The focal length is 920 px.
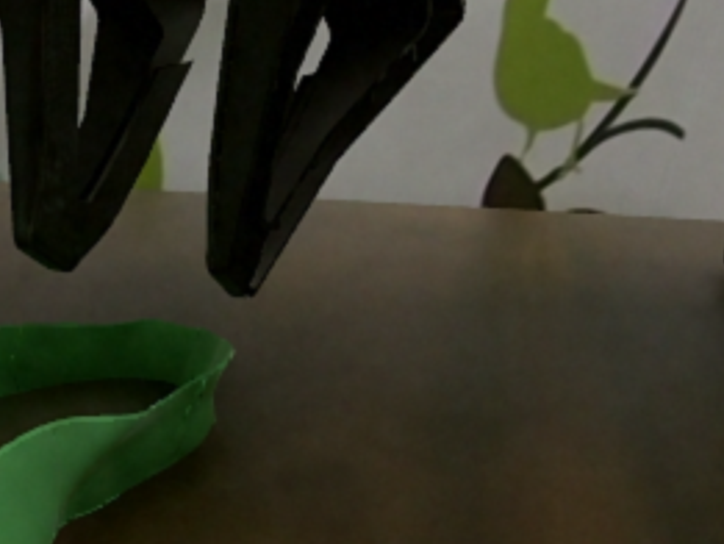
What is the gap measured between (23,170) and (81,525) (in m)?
0.057

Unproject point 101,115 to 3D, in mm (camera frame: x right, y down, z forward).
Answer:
(-49, -29, 173)

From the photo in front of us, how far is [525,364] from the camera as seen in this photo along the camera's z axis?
229 millimetres

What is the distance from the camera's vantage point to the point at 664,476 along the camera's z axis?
16.8cm

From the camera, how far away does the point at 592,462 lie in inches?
6.80

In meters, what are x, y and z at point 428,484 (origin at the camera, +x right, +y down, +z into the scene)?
(0.011, 0.037, 0.160)

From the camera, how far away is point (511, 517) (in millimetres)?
149

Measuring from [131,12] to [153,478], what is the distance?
3.59 inches

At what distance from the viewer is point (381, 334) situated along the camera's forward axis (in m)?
0.250

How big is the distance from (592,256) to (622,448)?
20.0cm

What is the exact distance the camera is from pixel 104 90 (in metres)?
0.178

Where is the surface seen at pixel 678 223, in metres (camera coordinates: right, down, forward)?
(0.155, -0.023, 0.466)

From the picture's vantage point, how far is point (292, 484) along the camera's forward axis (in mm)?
157

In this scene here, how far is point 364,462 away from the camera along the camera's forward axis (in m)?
0.167

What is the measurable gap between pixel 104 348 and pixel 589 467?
0.107 m

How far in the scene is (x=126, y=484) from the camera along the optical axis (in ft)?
0.493
